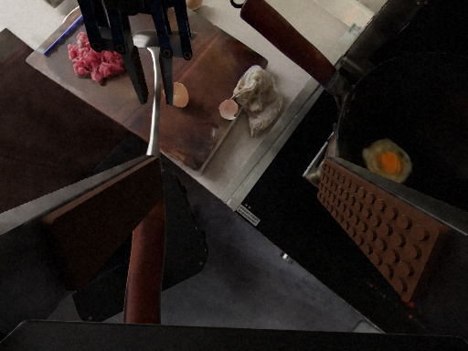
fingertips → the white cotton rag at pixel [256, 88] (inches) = 14.3
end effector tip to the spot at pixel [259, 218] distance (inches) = 13.2
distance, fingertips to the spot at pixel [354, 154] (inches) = 13.4
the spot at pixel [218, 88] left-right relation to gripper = left
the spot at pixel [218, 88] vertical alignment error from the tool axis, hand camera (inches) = 2.9 up
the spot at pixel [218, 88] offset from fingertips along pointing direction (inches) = 14.3
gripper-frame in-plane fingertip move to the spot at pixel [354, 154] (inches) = 8.5 right and 2.0 down
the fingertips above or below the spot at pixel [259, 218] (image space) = above
